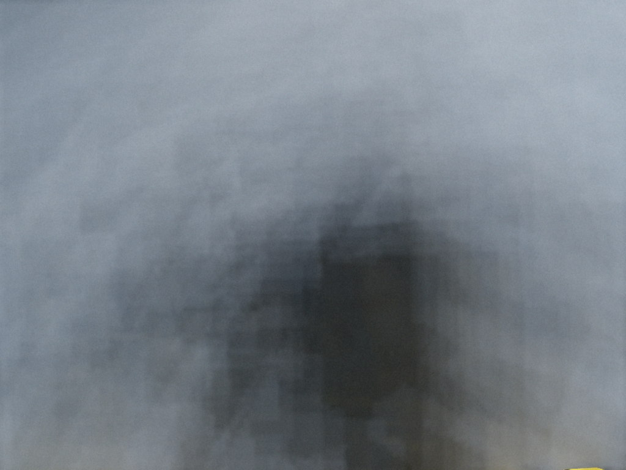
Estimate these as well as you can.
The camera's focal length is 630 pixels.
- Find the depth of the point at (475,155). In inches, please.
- Around 3in.
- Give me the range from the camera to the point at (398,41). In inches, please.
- Around 3in.
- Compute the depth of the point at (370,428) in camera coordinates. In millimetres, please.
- Around 78mm.
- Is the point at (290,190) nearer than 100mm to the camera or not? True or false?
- True.
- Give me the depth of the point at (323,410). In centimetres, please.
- Around 8cm.
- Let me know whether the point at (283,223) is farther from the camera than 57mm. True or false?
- True.
